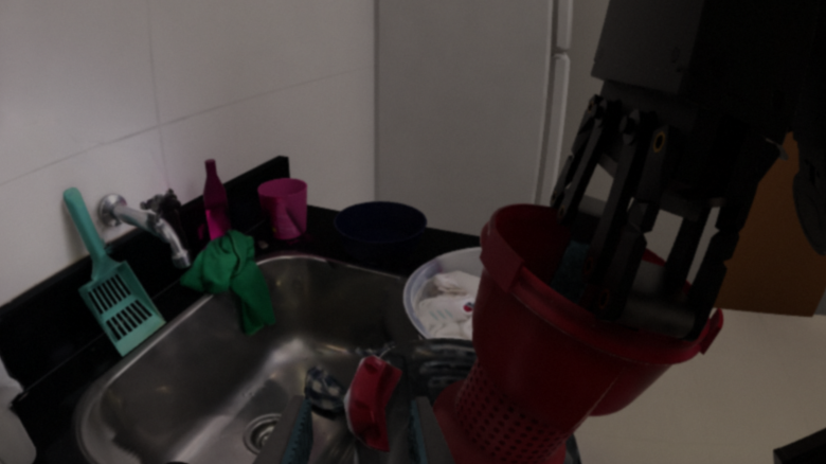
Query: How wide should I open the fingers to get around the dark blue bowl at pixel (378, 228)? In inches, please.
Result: 5.6 inches
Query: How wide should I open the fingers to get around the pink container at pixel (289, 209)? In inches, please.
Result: 3.4 inches
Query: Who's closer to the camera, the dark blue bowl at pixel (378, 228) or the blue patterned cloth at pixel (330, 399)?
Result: the blue patterned cloth
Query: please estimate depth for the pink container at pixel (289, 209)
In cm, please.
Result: 77.5 centimetres
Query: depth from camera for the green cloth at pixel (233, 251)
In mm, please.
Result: 680 millimetres
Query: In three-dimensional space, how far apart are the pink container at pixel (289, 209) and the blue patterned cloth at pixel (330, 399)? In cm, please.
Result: 34.8 centimetres
